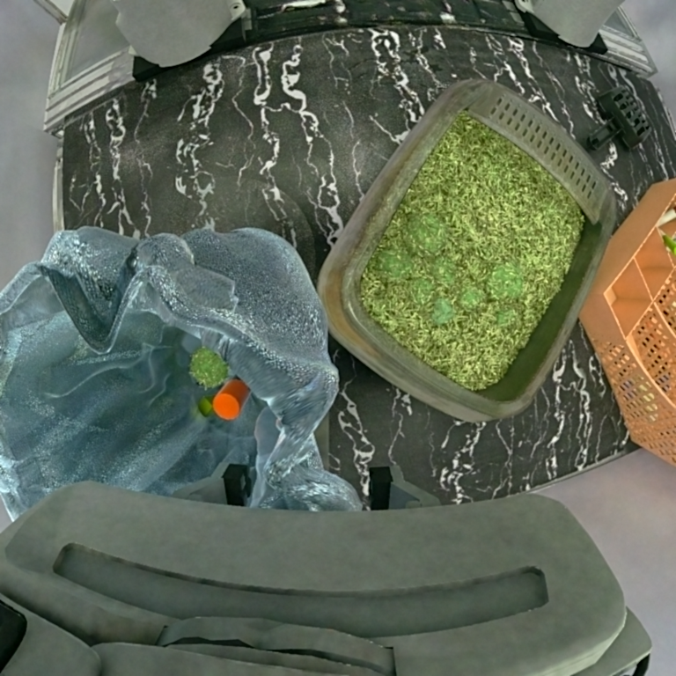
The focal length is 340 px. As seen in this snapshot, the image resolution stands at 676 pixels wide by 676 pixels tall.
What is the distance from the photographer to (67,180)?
0.356m

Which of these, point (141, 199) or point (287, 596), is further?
point (141, 199)

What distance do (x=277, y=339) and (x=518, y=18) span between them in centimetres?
64.5

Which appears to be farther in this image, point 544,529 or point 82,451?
point 82,451

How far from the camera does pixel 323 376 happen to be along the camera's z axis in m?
0.122

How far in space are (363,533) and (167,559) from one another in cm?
6.0

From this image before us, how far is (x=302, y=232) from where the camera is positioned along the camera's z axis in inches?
14.66

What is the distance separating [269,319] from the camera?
0.131m

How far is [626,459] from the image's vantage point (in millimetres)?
433

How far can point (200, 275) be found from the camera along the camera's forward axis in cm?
10.9

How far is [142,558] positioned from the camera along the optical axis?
0.072 m

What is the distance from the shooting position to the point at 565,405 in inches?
15.86

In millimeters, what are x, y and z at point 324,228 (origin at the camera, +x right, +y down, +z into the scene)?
(-16, -125, 372)

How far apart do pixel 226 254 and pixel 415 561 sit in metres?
0.127

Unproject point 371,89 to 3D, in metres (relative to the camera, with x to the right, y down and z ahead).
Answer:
(0.042, -0.314, 0.344)

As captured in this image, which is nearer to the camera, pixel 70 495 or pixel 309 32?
pixel 70 495

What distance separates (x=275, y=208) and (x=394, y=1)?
0.386 metres
